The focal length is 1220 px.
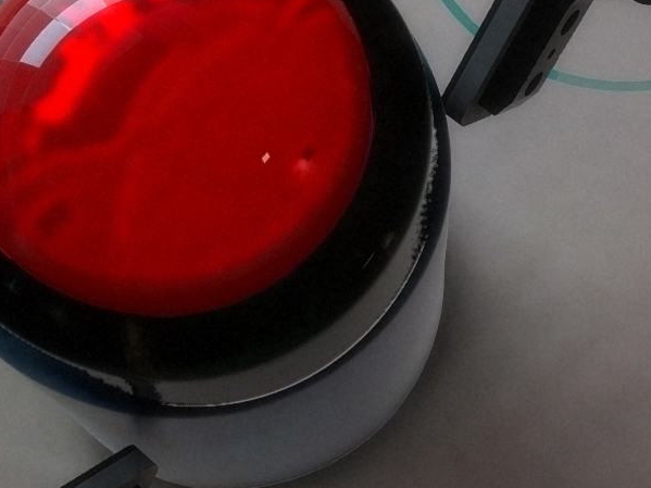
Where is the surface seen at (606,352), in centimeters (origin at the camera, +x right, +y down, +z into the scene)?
(7.1, 2.7, 31.1)

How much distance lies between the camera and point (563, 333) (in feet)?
1.028

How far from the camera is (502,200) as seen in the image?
328mm

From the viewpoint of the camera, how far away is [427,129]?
0.225 m

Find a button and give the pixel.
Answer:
(249, 126)

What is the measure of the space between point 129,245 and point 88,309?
0.051ft

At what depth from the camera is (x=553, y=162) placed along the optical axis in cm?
33.1

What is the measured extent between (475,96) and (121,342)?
0.326 ft

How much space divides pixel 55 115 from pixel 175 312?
0.041m

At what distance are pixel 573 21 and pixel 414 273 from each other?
0.235 ft

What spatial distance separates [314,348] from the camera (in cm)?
21.9

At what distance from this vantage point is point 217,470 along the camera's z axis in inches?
11.01

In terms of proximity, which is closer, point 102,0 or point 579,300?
point 102,0

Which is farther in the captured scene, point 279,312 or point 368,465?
point 368,465

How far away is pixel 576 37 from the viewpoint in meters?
0.344

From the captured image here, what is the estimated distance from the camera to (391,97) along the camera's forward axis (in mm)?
225

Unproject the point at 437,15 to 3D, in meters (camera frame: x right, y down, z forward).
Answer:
(0.032, -0.066, 0.351)

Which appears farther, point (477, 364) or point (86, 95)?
point (477, 364)
